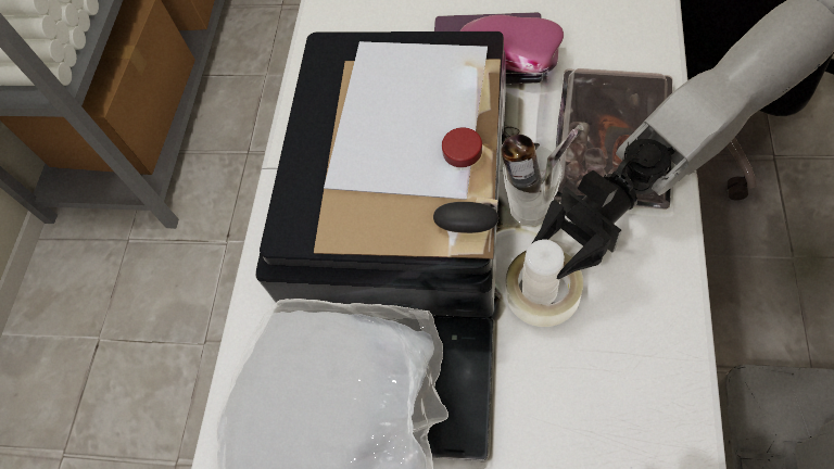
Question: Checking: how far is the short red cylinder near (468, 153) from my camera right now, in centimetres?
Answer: roughly 99 centimeters

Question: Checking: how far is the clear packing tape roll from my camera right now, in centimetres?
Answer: roughly 101 centimeters

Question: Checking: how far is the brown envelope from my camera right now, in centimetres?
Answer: roughly 99 centimeters

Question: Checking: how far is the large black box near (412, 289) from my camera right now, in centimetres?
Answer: roughly 99 centimeters

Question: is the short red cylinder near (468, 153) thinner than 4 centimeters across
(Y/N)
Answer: N

